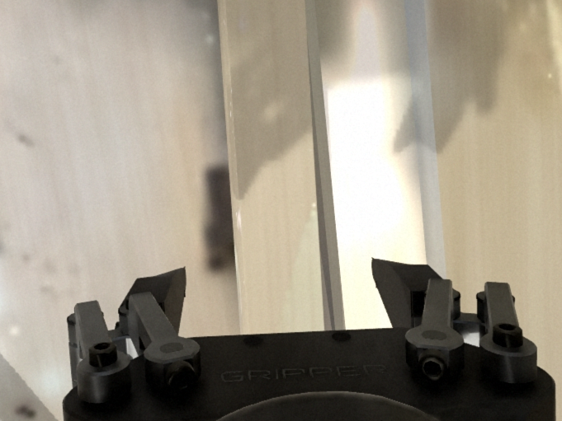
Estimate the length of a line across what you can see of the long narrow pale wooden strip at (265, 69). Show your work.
Physical span ≈ 4.1 cm
Opposite edges: (222, 72), (308, 67)
Apparent span = sqrt((308 - 222)^2 + (72 - 67)^2) = 86 px
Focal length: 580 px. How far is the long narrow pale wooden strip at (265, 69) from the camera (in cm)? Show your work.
Distance = focal length * physical span / apparent span = 580 * 4.1 / 86 = 27.7 cm
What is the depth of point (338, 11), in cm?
28.6
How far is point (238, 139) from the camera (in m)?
0.251
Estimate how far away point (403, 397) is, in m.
0.104
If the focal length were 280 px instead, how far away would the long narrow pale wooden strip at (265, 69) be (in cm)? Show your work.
Distance = focal length * physical span / apparent span = 280 * 4.1 / 86 = 13.3 cm
